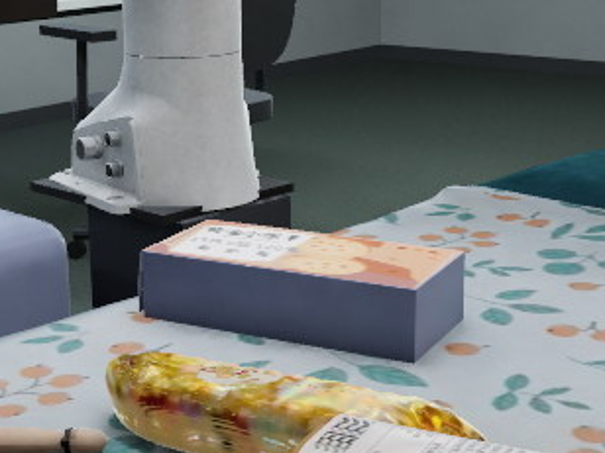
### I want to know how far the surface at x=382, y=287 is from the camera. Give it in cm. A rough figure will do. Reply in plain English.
About 78 cm from the camera.

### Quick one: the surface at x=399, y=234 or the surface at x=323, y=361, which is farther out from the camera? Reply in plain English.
The surface at x=399, y=234 is more distant.

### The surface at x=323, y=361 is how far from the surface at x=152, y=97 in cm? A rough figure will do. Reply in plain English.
Roughly 43 cm in a straight line.

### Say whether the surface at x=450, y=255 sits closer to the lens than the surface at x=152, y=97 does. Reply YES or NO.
YES

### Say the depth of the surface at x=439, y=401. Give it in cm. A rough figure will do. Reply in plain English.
About 73 cm.

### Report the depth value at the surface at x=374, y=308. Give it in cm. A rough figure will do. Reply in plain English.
Depth: 79 cm.

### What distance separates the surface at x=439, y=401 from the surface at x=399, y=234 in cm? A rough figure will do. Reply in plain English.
36 cm

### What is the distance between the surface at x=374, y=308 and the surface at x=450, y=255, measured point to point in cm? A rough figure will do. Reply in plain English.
It's about 8 cm.

